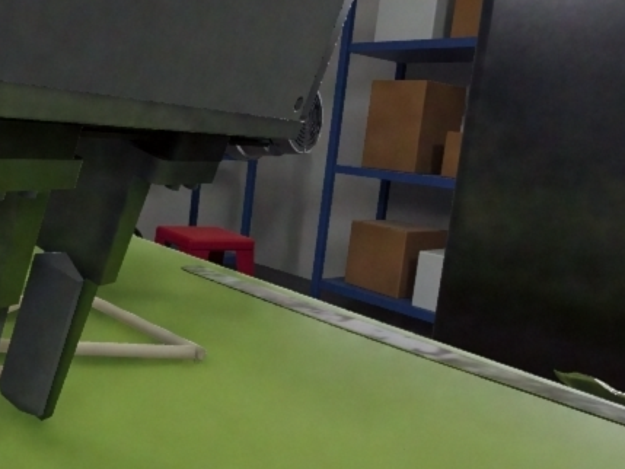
I want to know how far the spot at pixel <509, 466> is from the camera. Report lengths in meters.
Answer: 0.196
What's the distance to the spot at pixel <315, 351> from the camera position, in meters?
Answer: 0.264
What's the z-distance of the spot at pixel <497, 175> from the camera, in meters?
Answer: 0.453
Along the viewing direction, how far away is the spot at pixel <134, 456>, in meters?
Answer: 0.171
Work out how far the spot at pixel <297, 58> is from the camera's viewpoint. Report lengths in meters.
Answer: 0.180
Depth estimate for the spot at pixel <526, 344>, please. Report lengths in meters.
Answer: 0.445
What distance is the spot at pixel <544, 245> from the camera at, in meters?
Answer: 0.437
